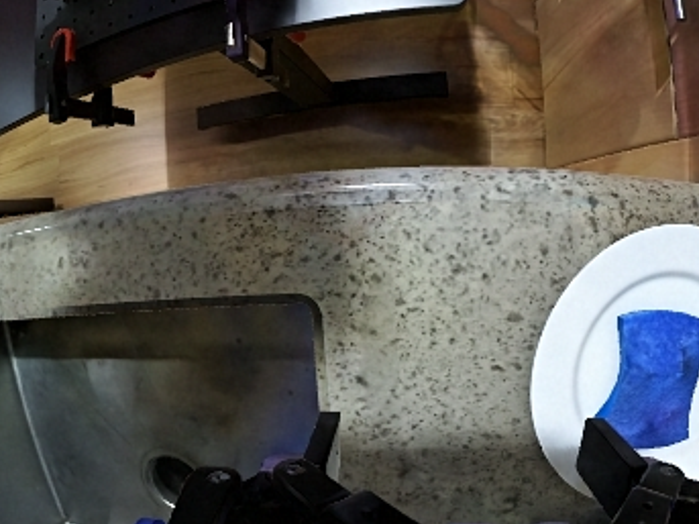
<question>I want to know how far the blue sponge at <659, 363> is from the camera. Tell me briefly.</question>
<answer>Looks like 269 mm.</answer>
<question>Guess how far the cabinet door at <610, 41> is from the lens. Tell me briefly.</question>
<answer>Looks like 561 mm.</answer>
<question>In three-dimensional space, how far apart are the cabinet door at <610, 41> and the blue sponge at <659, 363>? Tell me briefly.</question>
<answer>Around 516 mm, point to point.</answer>
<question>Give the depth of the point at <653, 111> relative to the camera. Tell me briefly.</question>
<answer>Depth: 461 mm.</answer>
